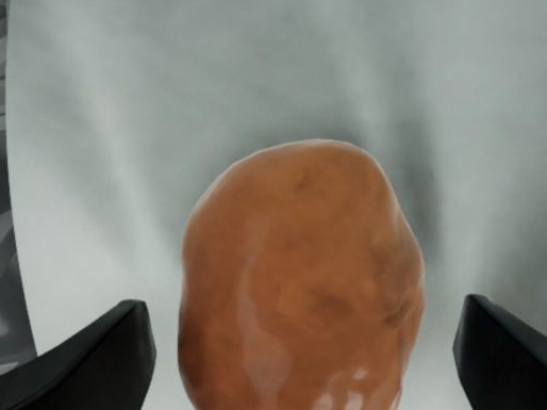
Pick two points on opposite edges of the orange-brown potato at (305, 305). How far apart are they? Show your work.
Actual size ≈ 5.6 cm
Edges: (179, 300), (423, 310)
Size in pixels = √((423 - 179)² + (310 - 300)²) = 244 px
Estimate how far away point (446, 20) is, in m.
0.110
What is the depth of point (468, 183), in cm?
12.7
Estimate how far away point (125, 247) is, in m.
0.136
